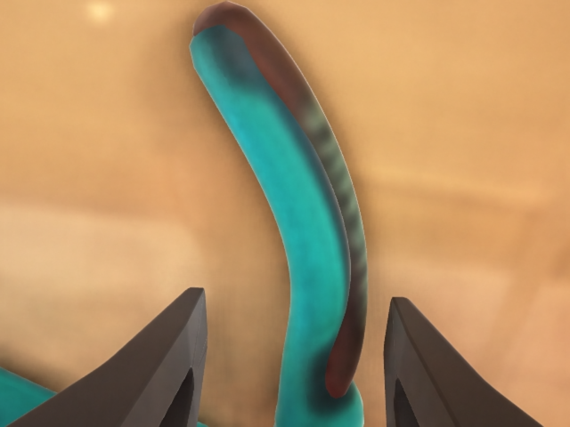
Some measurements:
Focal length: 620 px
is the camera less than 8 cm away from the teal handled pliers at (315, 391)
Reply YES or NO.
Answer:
NO
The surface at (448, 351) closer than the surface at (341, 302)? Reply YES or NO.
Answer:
YES
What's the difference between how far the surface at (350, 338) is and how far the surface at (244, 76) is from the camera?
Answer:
about 2.2 cm
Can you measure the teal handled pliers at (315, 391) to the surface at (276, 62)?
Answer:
about 6.1 cm
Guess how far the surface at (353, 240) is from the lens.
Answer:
about 10.9 cm
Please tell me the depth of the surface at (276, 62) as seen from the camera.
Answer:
about 9.5 cm
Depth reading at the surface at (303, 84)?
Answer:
about 9.8 cm
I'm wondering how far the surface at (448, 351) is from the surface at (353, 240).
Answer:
about 2.7 cm
